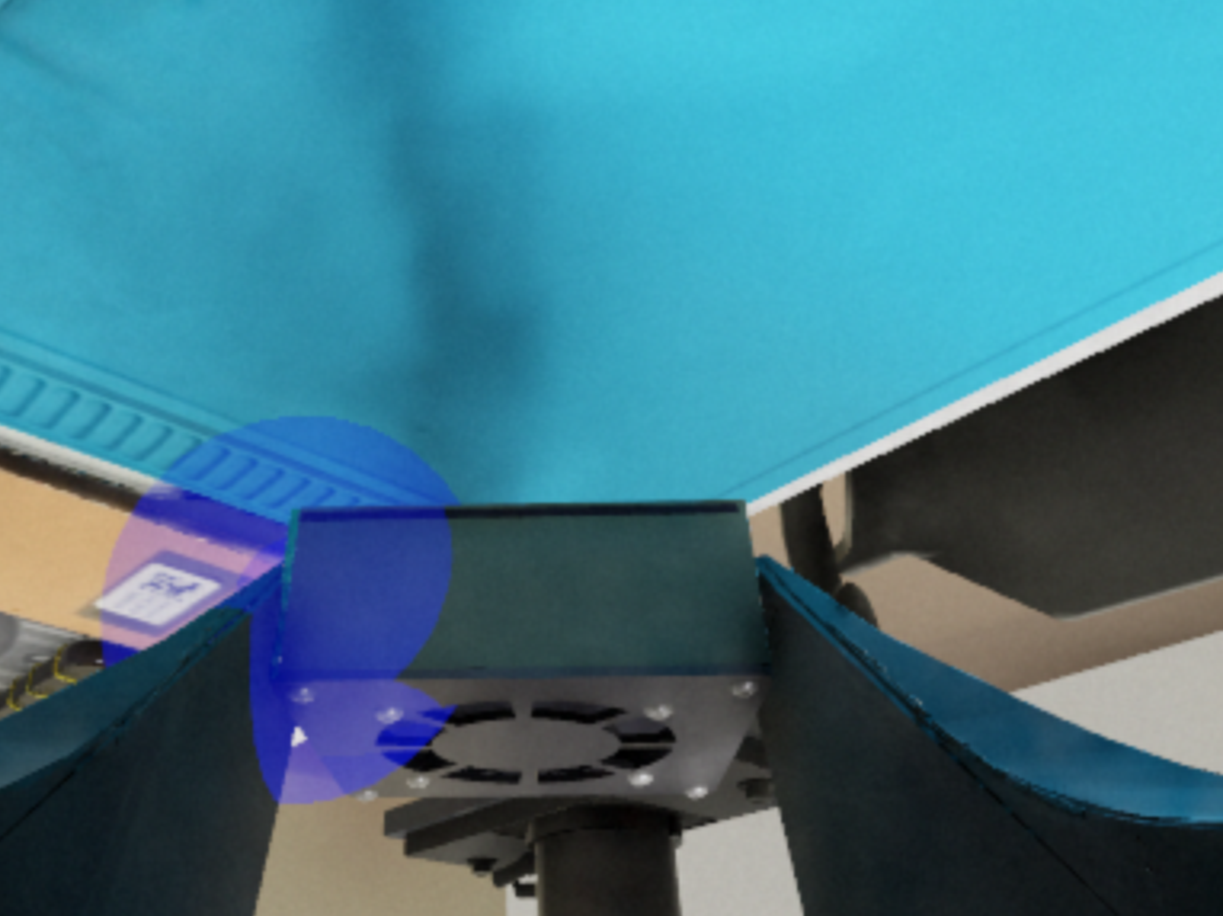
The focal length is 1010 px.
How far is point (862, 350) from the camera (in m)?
0.20
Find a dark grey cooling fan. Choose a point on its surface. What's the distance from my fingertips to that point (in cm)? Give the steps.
Where the fingertips would meet: pixel (520, 549), depth: about 14.3 cm
Dark grey cooling fan: pixel (552, 603), depth: about 13.1 cm
Ahead = object depth - fingertip depth = 13.1 - 14.3 = -1.2 cm
Right of the fingertips: about 0.4 cm
Down from the fingertips: about 0.5 cm
Straight-line distance = sqrt(ahead^2 + right^2 + down^2) = sqrt((-1.2)^2 + 0.4^2 + 0.5^2) = 1.4 cm
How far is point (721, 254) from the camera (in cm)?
18.1
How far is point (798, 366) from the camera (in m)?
0.21
